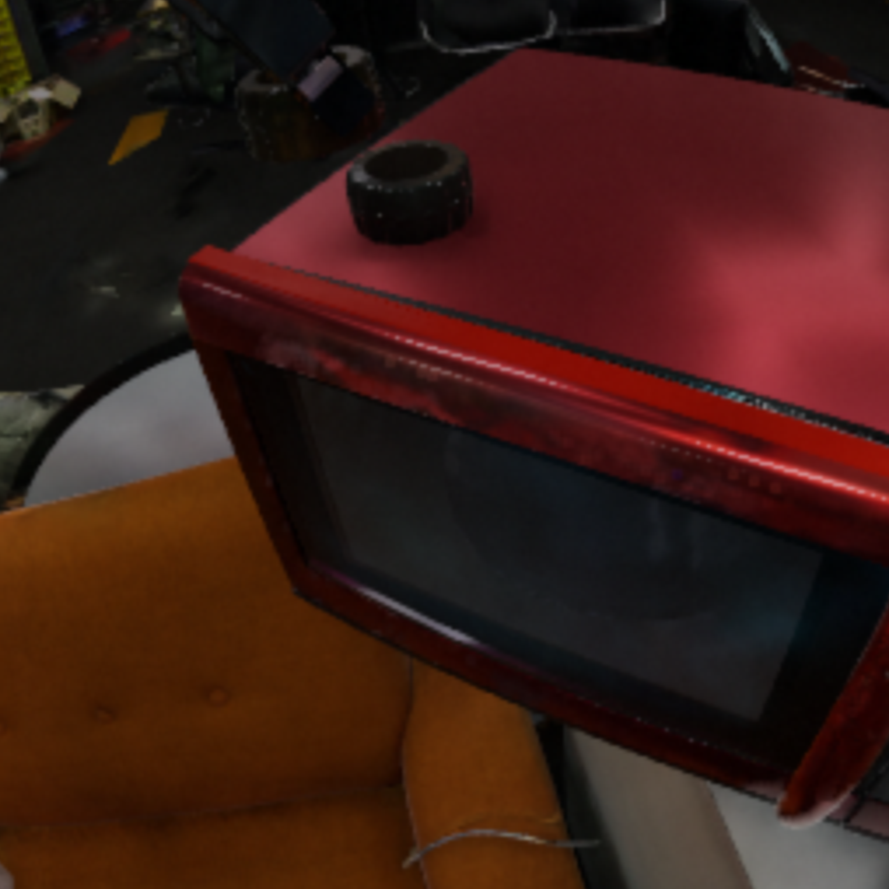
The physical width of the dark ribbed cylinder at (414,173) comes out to 60 millimeters.
